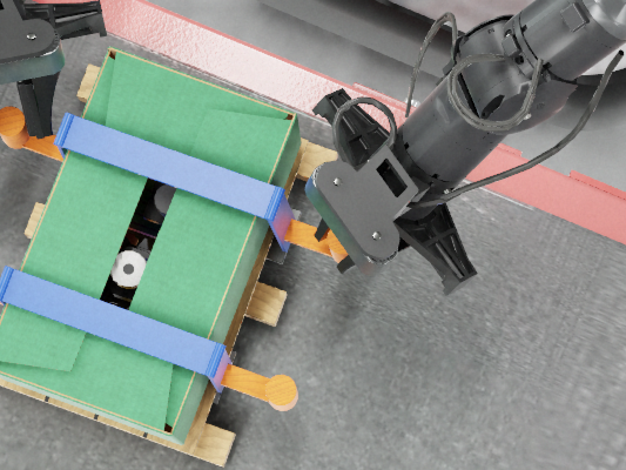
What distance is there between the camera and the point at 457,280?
5.873 feet

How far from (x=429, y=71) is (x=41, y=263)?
3.103 feet

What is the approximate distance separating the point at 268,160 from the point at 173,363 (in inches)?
6.20

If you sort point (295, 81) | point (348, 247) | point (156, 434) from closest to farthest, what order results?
1. point (348, 247)
2. point (156, 434)
3. point (295, 81)

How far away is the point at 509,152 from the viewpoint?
1.969 meters

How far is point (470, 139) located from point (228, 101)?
0.651 feet

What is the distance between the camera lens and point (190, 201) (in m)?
1.817

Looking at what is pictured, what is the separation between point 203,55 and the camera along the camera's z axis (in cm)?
198.2

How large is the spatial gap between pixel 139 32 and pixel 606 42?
46.4 centimetres

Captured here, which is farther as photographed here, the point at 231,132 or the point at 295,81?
the point at 295,81

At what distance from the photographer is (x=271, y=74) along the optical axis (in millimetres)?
1979

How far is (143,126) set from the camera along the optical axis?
182.5 cm

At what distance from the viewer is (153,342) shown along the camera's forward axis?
1.799 meters

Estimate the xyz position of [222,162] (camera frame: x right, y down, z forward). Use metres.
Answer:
(-0.063, -0.051, 1.820)

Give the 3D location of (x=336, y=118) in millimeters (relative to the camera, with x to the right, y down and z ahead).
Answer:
(16, -79, 1762)

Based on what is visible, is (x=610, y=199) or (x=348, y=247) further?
(x=610, y=199)

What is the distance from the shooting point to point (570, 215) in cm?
196.0
